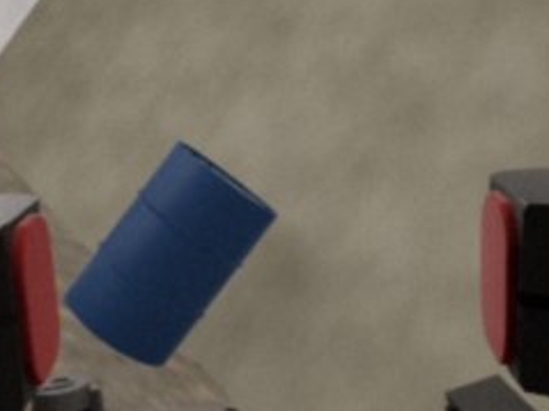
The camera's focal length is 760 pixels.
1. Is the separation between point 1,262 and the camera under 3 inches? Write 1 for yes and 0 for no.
0
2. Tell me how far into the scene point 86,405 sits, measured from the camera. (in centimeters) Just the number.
93.9
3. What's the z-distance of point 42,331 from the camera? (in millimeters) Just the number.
159
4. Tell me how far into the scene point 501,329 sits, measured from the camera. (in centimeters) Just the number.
15.2
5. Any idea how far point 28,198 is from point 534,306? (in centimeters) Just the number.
11.4
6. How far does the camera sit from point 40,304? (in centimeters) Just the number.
15.8
